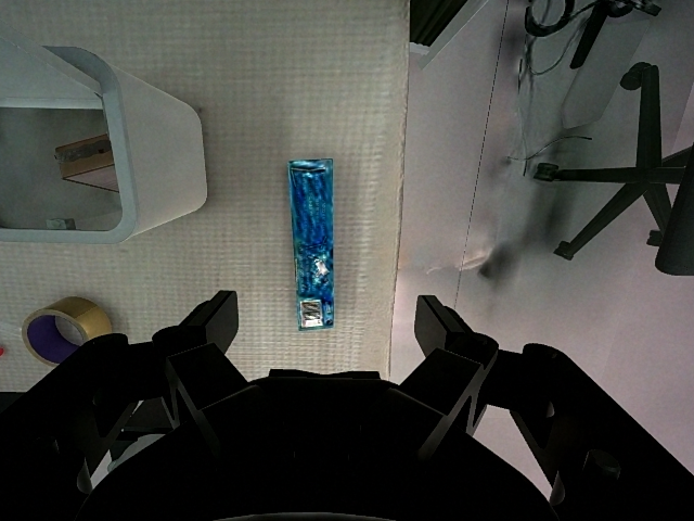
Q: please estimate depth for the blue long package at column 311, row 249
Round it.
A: Roughly 0.37 metres
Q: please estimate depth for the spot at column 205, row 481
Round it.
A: Roughly 0.05 metres
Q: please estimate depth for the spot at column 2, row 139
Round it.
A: Roughly 0.25 metres
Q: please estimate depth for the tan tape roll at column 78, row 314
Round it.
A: Roughly 0.40 metres
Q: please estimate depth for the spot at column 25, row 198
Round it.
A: Roughly 0.27 metres
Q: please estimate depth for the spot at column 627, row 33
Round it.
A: Roughly 0.99 metres
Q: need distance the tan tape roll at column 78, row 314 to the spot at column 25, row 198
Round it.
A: Roughly 0.19 metres
